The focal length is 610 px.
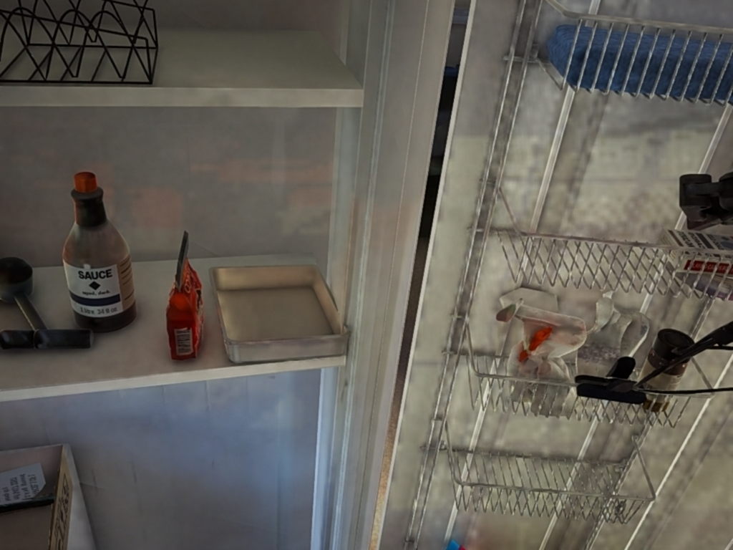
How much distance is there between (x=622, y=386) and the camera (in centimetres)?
68.7

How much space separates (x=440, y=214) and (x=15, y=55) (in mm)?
516

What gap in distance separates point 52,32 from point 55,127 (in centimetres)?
16.1

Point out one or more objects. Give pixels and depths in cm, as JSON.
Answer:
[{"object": "wire stand", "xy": [150, 77], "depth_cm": 63.2}, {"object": "red coffee bag", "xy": [181, 335], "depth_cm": 82.8}, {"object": "beige tray", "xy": [281, 305], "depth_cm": 97.5}, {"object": "sauce bottle", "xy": [114, 308], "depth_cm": 87.7}, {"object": "dark scoop", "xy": [13, 290], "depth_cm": 91.4}]

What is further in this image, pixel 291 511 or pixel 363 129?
pixel 291 511

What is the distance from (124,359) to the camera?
0.848 meters

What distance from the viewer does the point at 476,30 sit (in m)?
0.618

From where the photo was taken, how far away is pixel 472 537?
1086 millimetres

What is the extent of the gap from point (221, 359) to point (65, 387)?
20.2 cm

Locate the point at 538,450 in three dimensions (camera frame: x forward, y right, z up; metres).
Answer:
(0.958, 0.270, -0.275)

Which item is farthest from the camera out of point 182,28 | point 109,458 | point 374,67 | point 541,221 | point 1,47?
point 109,458

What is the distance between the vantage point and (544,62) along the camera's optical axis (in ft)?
2.063

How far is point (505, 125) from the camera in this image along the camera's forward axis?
0.671 meters

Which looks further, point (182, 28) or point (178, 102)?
point (182, 28)

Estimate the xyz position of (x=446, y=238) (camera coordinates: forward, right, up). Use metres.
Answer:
(0.751, 0.098, 0.044)

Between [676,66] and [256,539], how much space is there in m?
1.453

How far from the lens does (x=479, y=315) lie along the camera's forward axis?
0.813 metres

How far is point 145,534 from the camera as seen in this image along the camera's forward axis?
4.759 feet
